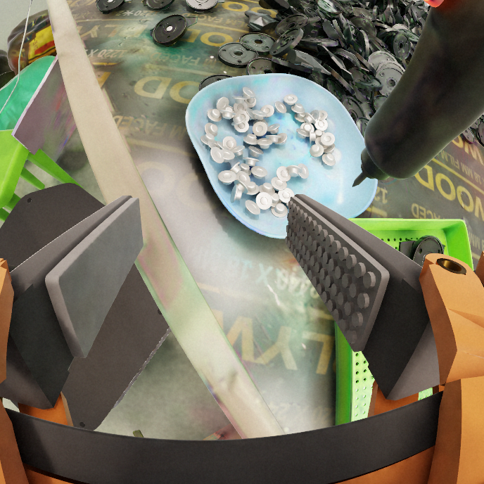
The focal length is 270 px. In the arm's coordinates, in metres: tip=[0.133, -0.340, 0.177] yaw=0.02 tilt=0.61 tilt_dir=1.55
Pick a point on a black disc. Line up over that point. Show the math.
Black disc: at (229, 55)
Where the gripper would land: (208, 255)
Offset right in the picture ≈ 0.023 m
Offset up in the picture ≈ 0.211 m
Picture right, in the arm's axes = (cos(yaw), sin(yaw)) = (cos(0.02), sin(0.02)) = (1.000, 0.020)
Picture up, in the arm's axes = (-sin(yaw), cos(yaw)) = (-0.020, 1.000)
Move = offset right * picture right + offset up * picture up = 0.023 * (1.000, 0.020) + 0.211 * (-0.020, 1.000) = (0.019, 0.211) m
New position = tip + move = (0.133, -0.340) + (0.019, 0.211) = (0.152, -0.129) m
Length of the move = sqrt(0.019^2 + 0.211^2) = 0.212 m
Already lined up (within 0.02 m)? 0.212 >= 0.02, so no
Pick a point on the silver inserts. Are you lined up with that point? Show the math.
Silver inserts: at (240, 118)
Where the gripper would land: (208, 255)
Offset right in the picture ≈ 0.027 m
Offset up in the picture ≈ 0.109 m
Picture right, in the arm's axes = (cos(yaw), sin(yaw)) = (cos(0.02), sin(0.02)) = (1.000, 0.020)
Picture up, in the arm's axes = (-sin(yaw), cos(yaw)) = (-0.020, 1.000)
Move = offset right * picture right + offset up * picture up = 0.027 * (1.000, 0.020) + 0.109 * (-0.020, 1.000) = (0.025, 0.110) m
New position = tip + move = (0.133, -0.340) + (0.025, 0.110) = (0.158, -0.230) m
Length of the move = sqrt(0.025^2 + 0.110^2) = 0.113 m
Lined up (within 0.02 m)? 0.113 >= 0.02, so no
